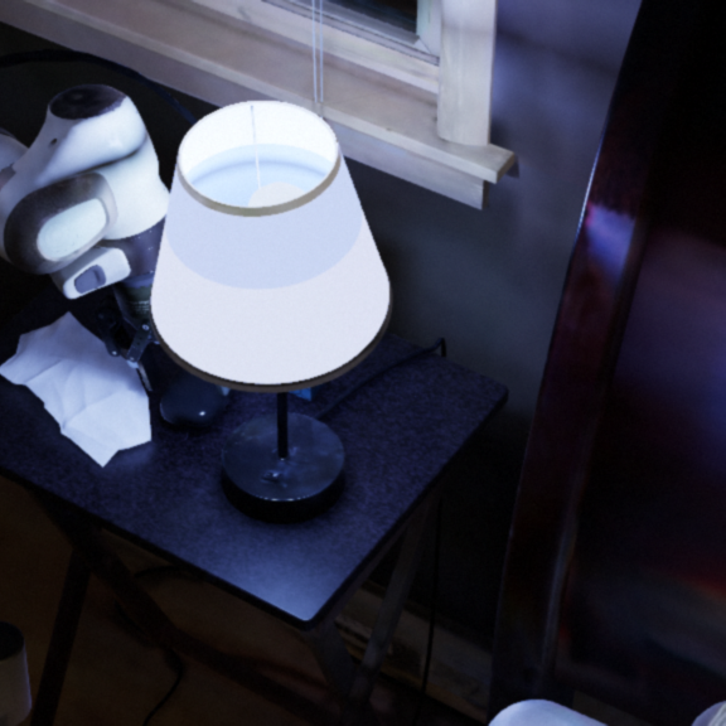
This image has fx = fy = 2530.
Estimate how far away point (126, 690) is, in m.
3.103
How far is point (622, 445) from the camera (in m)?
2.246
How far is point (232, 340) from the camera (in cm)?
218.1
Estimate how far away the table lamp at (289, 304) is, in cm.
222.9
